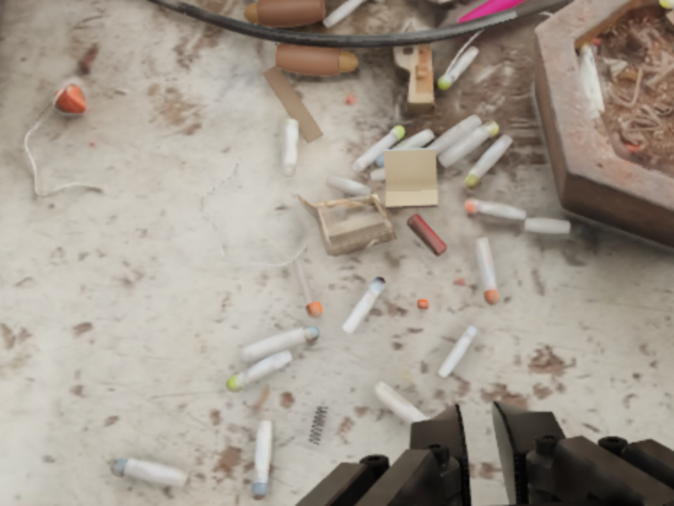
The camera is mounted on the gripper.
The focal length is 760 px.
For the fingertips to be even with the brown hexagonal container located at (628, 150), the arm must advance 62 millimeters.
The gripper-frame vertical offset from the gripper line to the small open tan box located at (367, 218) comes out to 53 millimeters up.
According to the wrist camera, the brown hexagonal container located at (628, 150) sits relative to the claw's center line at 80 millimeters up.
Relative to my fingers, pixel (628, 167) is on my right.
Counting only the direction the gripper points, the small open tan box located at (367, 218) is ahead of the jaw tips by 86 millimeters.
In the wrist camera image, pointing straight at pixel (628, 167) requires the gripper to move up.
